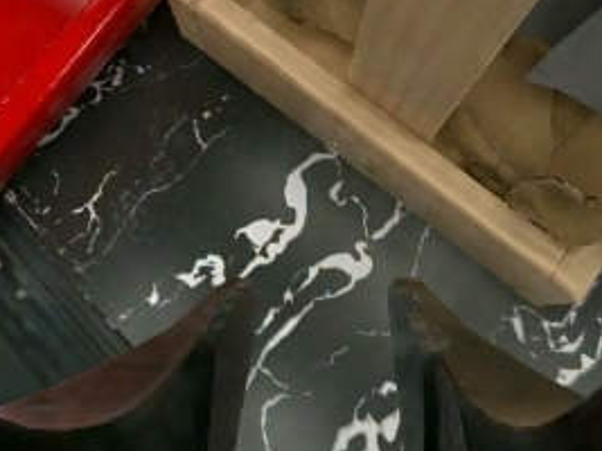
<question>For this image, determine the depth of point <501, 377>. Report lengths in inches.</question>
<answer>3.4</answer>
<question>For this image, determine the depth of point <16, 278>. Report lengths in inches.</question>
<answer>12.8</answer>
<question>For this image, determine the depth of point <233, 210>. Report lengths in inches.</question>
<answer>12.9</answer>
